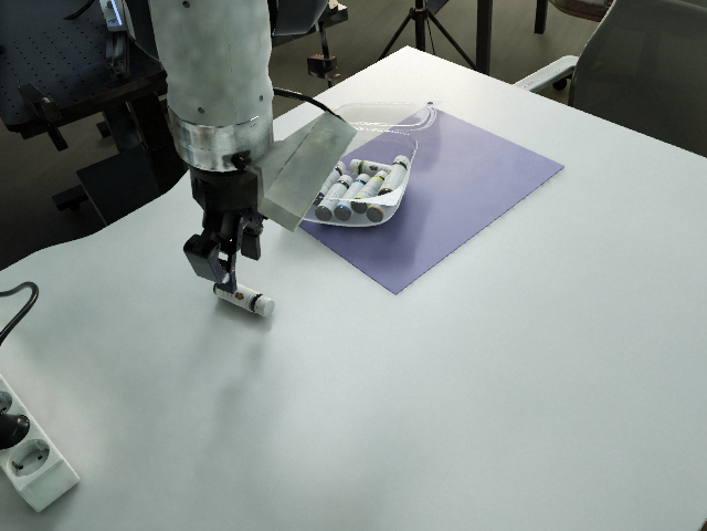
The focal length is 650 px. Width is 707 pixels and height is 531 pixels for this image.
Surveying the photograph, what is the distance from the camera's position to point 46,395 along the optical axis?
2.340ft

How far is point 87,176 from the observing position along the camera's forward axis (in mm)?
2063

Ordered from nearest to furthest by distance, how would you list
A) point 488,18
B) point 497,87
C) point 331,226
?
point 331,226, point 497,87, point 488,18

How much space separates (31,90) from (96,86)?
0.331 feet

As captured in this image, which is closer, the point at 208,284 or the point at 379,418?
the point at 379,418

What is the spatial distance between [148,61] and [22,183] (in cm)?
147.0

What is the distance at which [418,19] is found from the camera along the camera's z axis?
1.773m

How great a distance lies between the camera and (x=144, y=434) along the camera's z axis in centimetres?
66.5

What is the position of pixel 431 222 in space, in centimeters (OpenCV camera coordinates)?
(10.1, -5.5, 84.6)

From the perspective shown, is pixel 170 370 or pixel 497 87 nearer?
pixel 170 370

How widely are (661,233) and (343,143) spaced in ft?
1.429

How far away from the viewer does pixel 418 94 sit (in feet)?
3.550

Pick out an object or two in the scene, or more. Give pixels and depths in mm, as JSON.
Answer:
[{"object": "white power strip", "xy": [32, 457], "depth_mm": 629}, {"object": "black power cable", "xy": [35, 289], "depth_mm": 697}]

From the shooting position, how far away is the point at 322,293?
0.779 m

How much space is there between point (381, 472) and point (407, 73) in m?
0.750

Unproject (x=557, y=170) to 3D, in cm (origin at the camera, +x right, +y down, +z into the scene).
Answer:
(28.0, -13.0, 89.5)

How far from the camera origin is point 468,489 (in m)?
0.587

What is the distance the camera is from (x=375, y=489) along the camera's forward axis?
59.6 cm
